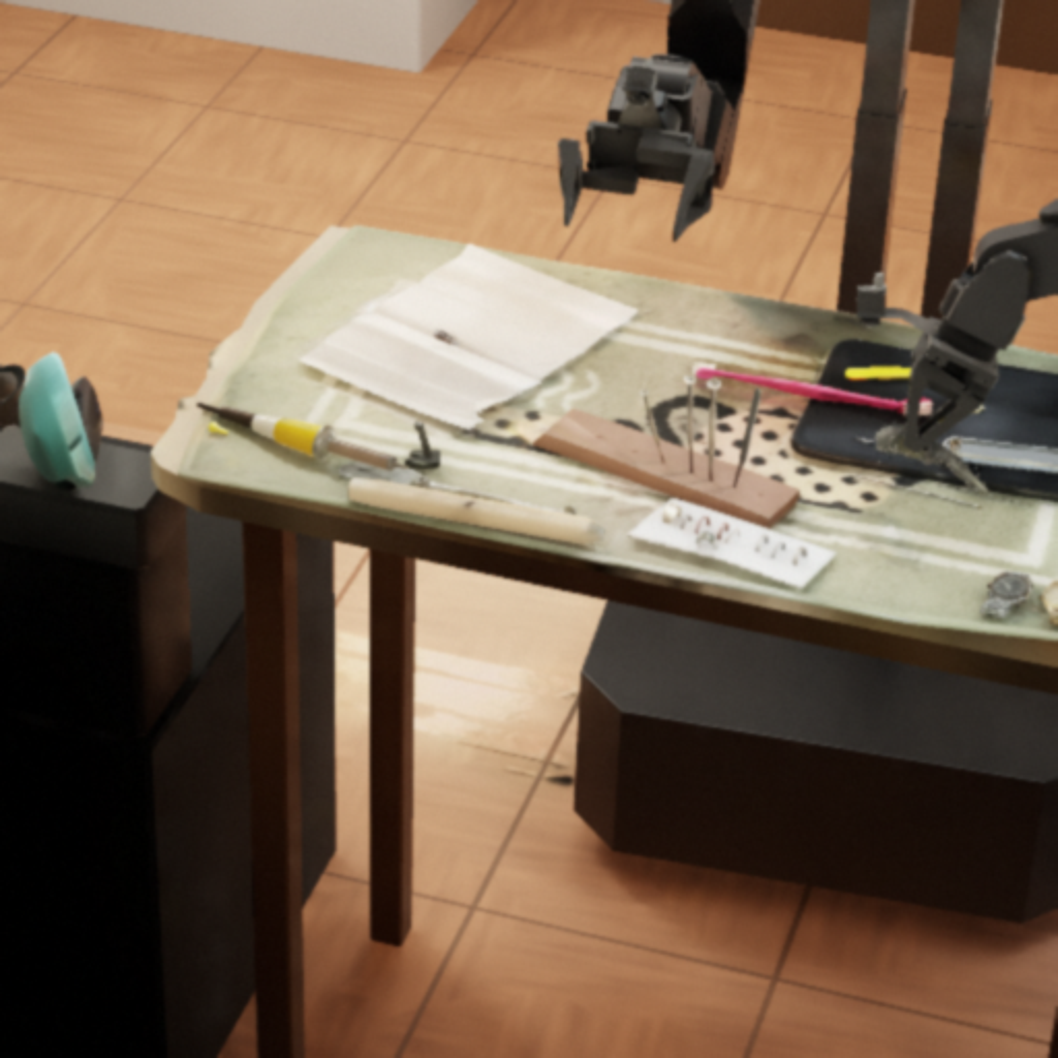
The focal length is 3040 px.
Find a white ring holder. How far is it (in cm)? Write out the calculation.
Pixel: (685, 542)
Edges: (649, 516), (822, 569)
Apparent size = sqrt((822 - 649)^2 + (569 - 516)^2) = 181 px
Actual size: about 16.4 cm
Distance = focal length * actual size / apparent size = 3040 * 16.4 / 181 = 275.4 cm
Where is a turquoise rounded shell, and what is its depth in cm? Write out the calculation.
Pixel: (40, 403)
Edges: (33, 365), (67, 479)
Apparent size = sqrt((67 - 33)^2 + (479 - 365)^2) = 119 px
Actual size: about 10.9 cm
Distance = focal length * actual size / apparent size = 3040 * 10.9 / 119 = 278.5 cm
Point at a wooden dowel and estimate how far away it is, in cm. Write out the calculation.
Pixel: (488, 511)
Edges: (349, 488), (605, 534)
Apparent size = sqrt((605 - 349)^2 + (534 - 488)^2) = 260 px
Actual size: about 23.3 cm
Distance = focal length * actual size / apparent size = 3040 * 23.3 / 260 = 272.4 cm
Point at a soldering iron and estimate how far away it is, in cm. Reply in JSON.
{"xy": [310, 441], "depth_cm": 274.7}
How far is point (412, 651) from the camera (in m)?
3.296
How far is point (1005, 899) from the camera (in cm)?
348.8
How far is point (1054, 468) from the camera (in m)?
2.749
